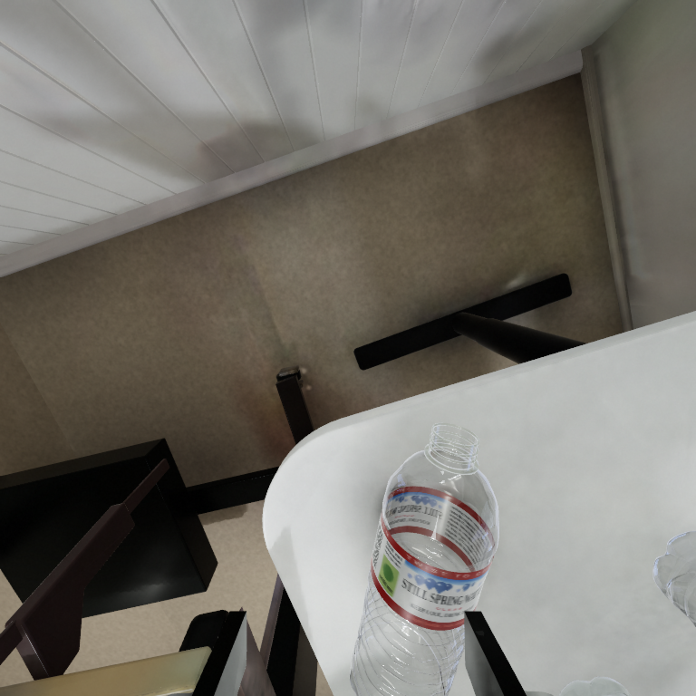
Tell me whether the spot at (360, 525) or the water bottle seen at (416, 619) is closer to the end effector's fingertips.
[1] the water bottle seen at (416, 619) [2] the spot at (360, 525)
[1]
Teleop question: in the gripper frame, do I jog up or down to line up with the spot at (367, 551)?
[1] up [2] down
[2]
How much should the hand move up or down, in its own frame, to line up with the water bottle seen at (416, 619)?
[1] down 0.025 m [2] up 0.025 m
[1]
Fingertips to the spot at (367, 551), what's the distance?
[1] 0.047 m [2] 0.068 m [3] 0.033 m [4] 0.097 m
[4]
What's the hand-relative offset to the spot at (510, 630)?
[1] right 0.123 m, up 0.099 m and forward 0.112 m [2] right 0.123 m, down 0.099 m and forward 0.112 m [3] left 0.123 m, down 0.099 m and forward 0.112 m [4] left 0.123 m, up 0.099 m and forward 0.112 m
[2]
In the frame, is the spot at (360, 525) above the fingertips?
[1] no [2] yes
[2]
